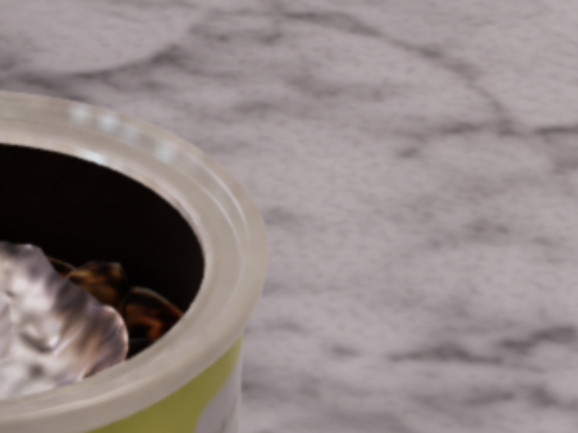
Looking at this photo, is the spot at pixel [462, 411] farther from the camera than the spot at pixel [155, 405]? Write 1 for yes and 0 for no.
1

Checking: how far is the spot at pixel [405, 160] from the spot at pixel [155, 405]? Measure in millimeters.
191 mm

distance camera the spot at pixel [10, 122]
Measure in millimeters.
388 mm

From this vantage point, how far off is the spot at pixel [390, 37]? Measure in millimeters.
565 mm

